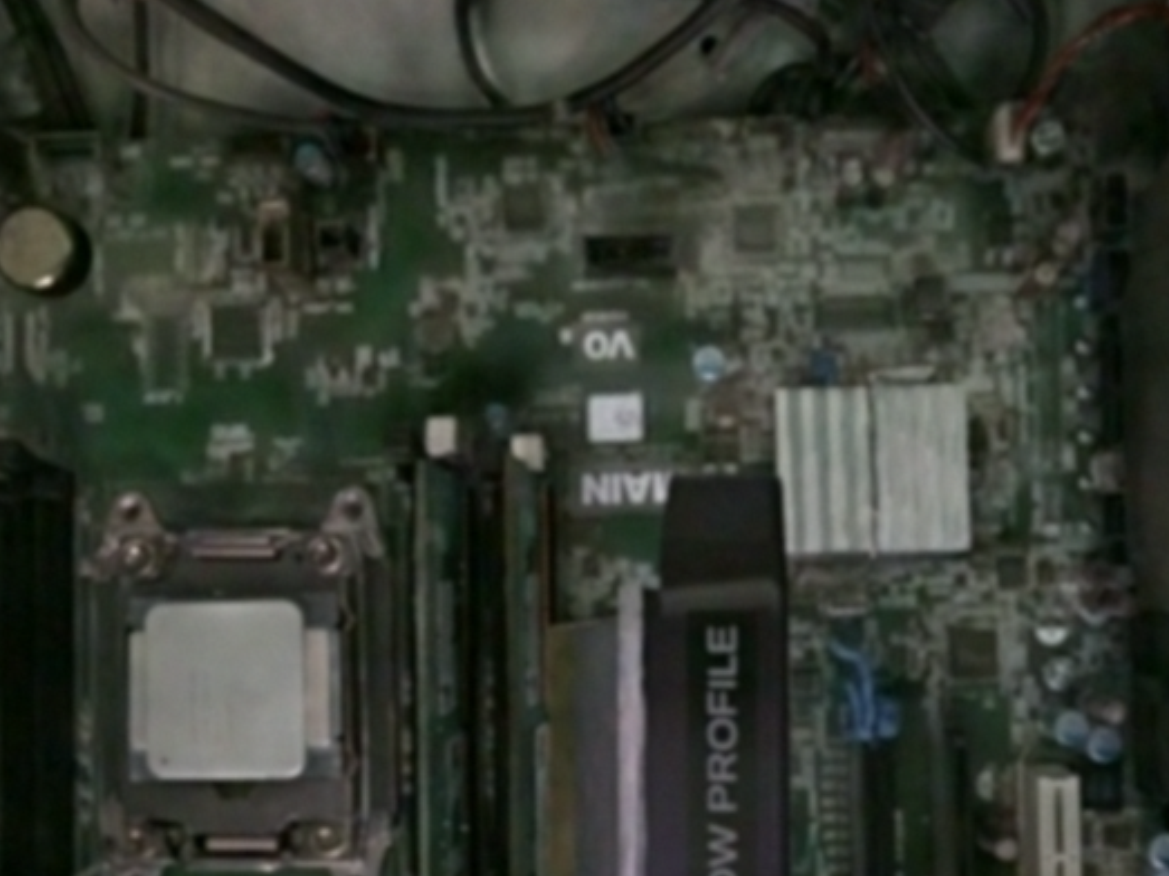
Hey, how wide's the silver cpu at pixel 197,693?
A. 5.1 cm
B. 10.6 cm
A
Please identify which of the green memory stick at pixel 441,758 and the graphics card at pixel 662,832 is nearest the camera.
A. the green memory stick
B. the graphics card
B
